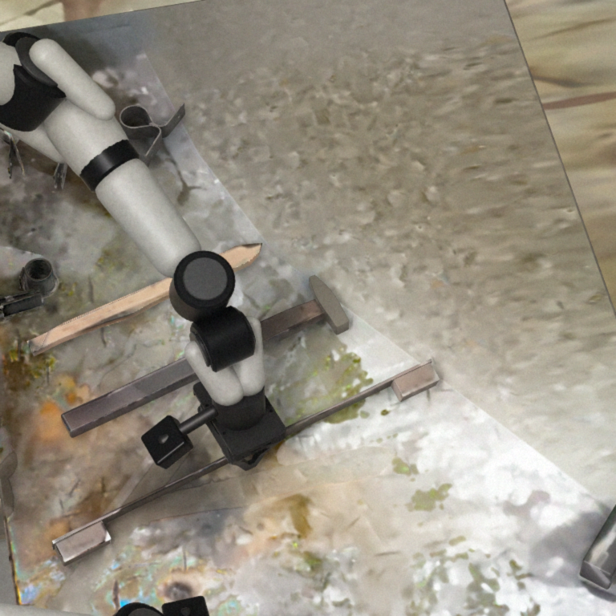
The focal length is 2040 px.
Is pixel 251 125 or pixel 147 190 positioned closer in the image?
pixel 147 190

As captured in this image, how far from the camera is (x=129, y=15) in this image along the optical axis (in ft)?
8.784

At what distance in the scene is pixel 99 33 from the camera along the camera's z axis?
266.0cm

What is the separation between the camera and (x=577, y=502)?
2.269 meters

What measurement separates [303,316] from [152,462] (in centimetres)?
25.2

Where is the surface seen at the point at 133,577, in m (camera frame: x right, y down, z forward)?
(-0.190, 0.293, 2.220)

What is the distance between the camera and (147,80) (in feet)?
8.579

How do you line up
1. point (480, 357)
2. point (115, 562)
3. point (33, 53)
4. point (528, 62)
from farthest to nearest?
point (528, 62) > point (480, 357) > point (115, 562) > point (33, 53)

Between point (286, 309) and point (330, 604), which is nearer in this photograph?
point (330, 604)

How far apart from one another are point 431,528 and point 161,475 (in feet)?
1.008

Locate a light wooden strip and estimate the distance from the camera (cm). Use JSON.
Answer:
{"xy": [111, 315], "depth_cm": 240.1}

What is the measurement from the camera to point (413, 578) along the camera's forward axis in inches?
87.31

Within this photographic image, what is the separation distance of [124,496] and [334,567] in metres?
0.249

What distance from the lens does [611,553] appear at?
7.196ft

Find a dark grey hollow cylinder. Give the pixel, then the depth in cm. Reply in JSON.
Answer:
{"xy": [42, 270], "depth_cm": 243.9}

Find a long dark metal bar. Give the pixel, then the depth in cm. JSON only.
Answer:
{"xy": [67, 545], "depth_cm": 221.2}

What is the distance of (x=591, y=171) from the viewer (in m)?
3.505

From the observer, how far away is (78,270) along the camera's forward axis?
244.9 cm

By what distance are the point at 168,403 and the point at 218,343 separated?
25.3 cm

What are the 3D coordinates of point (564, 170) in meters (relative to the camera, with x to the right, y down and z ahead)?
(0.317, -0.170, 2.531)
